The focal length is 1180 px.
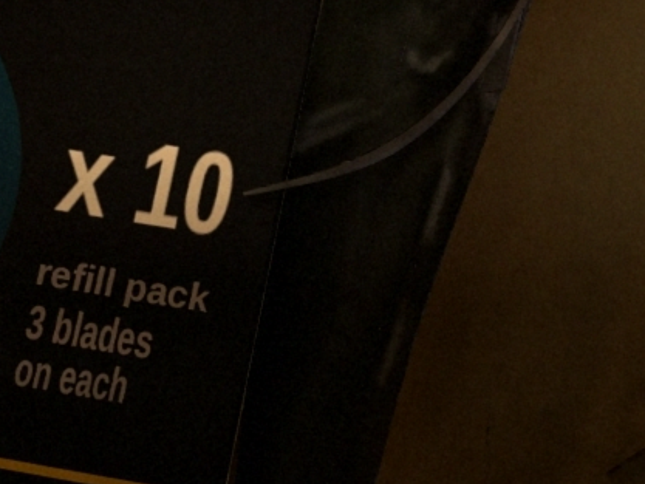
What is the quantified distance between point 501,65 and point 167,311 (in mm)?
49

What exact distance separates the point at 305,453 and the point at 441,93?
0.047 m

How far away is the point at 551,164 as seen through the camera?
0.165m

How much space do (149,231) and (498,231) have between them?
5.6 centimetres

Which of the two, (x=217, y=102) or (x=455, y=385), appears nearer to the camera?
(x=217, y=102)

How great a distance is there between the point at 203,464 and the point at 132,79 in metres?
0.047

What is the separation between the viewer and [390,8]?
0.140m

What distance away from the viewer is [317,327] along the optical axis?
14.5 centimetres

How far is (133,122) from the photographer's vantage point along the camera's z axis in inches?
5.63

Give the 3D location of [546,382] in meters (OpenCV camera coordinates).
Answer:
(0.029, 0.018, 0.153)

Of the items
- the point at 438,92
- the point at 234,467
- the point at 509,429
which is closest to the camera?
the point at 438,92

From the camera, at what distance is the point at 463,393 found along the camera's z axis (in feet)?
0.561

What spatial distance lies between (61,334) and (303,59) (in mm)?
44

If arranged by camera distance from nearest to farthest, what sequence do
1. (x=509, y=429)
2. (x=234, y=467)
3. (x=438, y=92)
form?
(x=438, y=92), (x=509, y=429), (x=234, y=467)

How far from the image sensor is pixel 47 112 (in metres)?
0.143

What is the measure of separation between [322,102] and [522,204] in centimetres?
4.0

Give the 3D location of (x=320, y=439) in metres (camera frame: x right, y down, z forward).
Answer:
(0.000, 0.024, 0.144)

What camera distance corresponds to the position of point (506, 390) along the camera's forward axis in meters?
0.161

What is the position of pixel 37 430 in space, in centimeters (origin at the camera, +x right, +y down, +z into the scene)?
(-3.4, 2.2, 14.0)

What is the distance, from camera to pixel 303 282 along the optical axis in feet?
0.478

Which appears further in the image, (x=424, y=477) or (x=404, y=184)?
(x=424, y=477)

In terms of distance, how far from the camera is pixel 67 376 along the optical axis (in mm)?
140

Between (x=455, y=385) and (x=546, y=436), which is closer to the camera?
(x=546, y=436)
